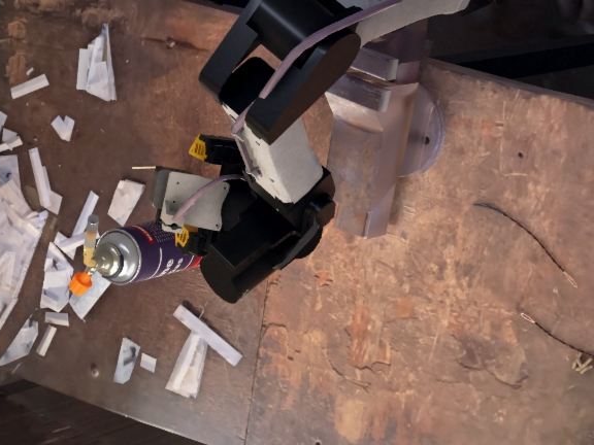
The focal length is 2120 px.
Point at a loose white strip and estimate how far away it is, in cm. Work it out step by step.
Location: (33, 153)
Edges: (34, 148), (47, 206)
Span in pixels = √((47 - 34)² + (206 - 148)²) = 59 px
True span ≈ 7.4 cm
Distance from the camera = focal length · true span / span in pixels = 2120 · 7.4 / 59 = 265.9 cm
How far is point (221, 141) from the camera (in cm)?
225.3
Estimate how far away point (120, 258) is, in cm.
232.2
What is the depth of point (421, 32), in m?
2.231
